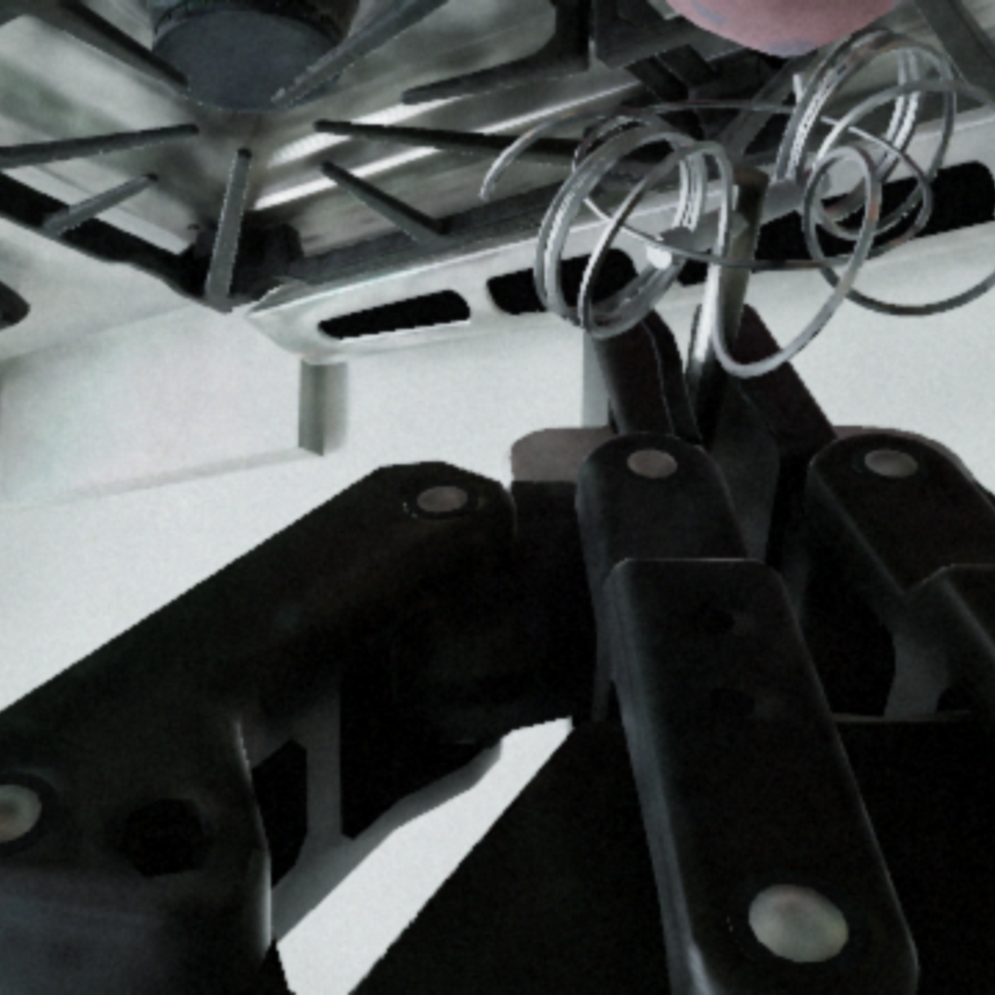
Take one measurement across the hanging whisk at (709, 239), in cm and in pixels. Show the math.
Actual size: about 4.1 cm
Endpoints: (567, 323), (973, 85)
Size in the image = sqrt((973 - 567)^2 + (323 - 85)^2) = 471 px
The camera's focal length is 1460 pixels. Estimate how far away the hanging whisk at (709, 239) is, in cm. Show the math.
Distance = focal length * actual size / size in the image = 1460 * 4.1 / 471 = 12.7 cm
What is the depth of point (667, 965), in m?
0.079
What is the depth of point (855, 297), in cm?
13.5
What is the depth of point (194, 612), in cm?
10.6
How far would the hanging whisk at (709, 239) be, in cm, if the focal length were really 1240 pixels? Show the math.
Distance = focal length * actual size / size in the image = 1240 * 4.1 / 471 = 10.8 cm
